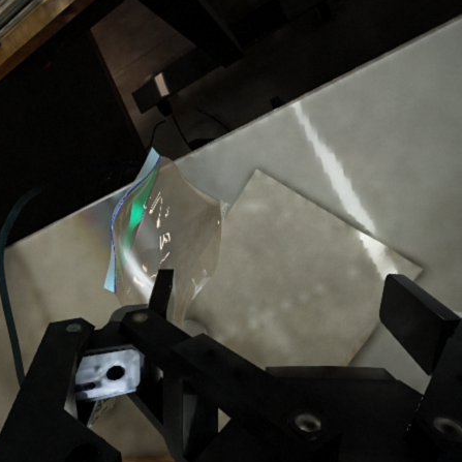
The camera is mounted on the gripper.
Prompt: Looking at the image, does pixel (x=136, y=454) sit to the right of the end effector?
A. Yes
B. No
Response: B. No

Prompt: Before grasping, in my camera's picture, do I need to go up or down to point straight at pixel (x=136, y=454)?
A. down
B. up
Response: A. down

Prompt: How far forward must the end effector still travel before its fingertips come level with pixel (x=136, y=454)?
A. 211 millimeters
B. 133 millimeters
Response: A. 211 millimeters

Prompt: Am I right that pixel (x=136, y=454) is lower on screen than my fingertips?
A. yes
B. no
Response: A. yes

